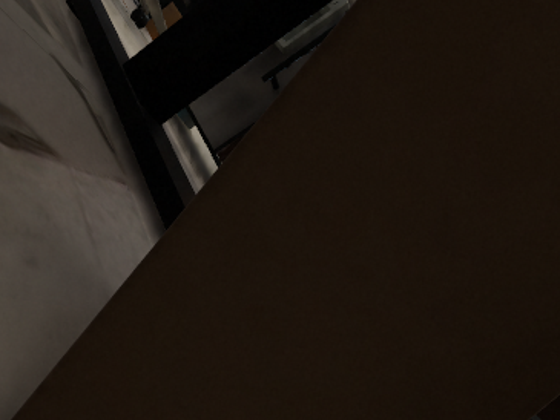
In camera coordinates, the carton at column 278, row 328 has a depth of 0.09 meters.
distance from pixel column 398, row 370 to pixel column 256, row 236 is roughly 0.05 meters
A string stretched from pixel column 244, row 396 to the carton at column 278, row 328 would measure 0.02 meters.
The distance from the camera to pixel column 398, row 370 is 0.09 meters.
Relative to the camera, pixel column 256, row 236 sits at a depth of 0.09 meters.
